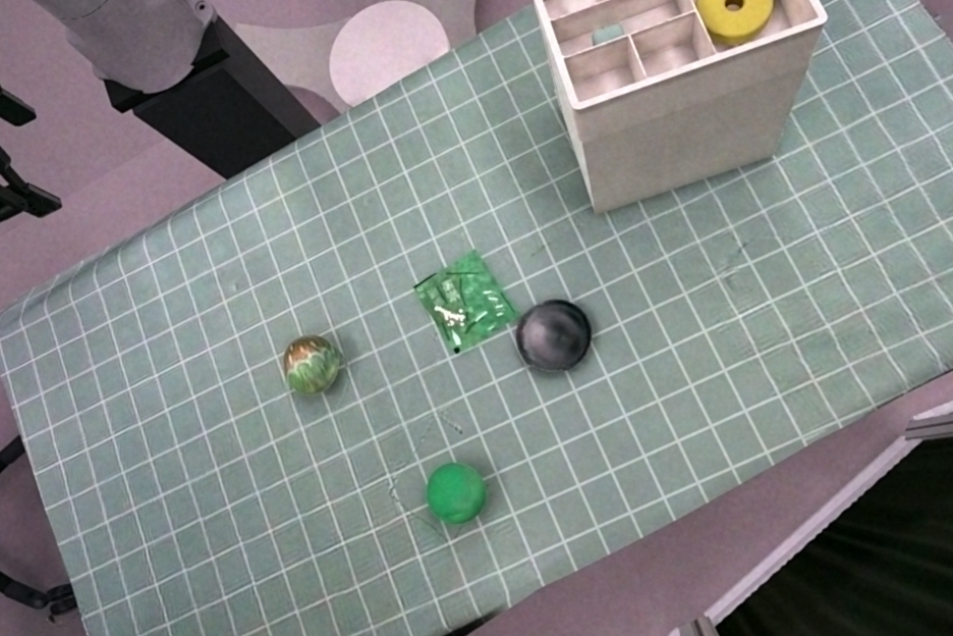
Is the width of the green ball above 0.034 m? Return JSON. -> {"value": true}
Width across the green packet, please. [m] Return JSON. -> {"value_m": 0.086}
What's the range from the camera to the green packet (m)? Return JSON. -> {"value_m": 0.854}
